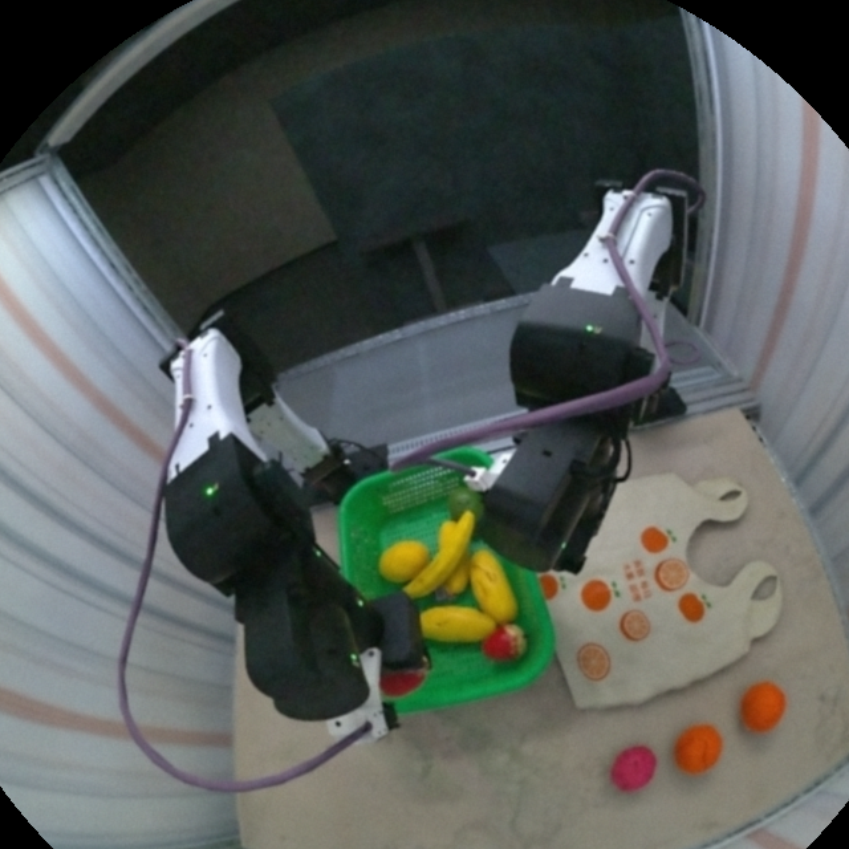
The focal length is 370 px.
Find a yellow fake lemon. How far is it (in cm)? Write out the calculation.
Pixel: (415, 561)
Edge pixels: (381, 561), (428, 561)
Size in the image = 428 - 381 = 47 px
Physical size ~ 7.5 cm
Distance from the camera = focal length * physical size / size in the image = 370 * 7.5 / 47 = 59.0 cm
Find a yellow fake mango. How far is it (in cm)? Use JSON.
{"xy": [498, 593], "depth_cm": 49.4}
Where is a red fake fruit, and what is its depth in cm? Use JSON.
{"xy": [508, 642], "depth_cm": 44.1}
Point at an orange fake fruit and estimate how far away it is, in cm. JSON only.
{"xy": [691, 759], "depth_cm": 26.6}
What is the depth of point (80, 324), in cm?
41.6
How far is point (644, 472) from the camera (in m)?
0.565
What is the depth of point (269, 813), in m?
0.399
